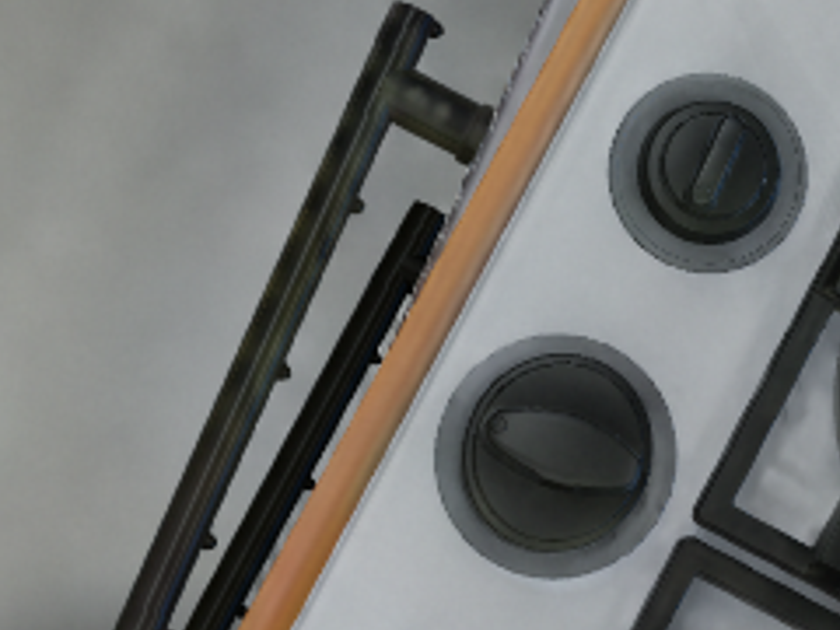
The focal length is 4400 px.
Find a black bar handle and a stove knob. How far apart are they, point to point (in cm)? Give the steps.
Black bar handle: pixel (271, 519), depth ≈ 146.7 cm
Stove knob: pixel (568, 488), depth ≈ 105.3 cm
Offset across the image ≈ 14.0 cm
Depth offset = 146.7 - 105.3 = 41.4 cm
Total distance = √(offset across the image² + depth offset²) = √(14.0² + 41.4²) = 43.7 cm
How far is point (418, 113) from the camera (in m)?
1.15
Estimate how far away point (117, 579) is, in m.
1.62
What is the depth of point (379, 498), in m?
1.06
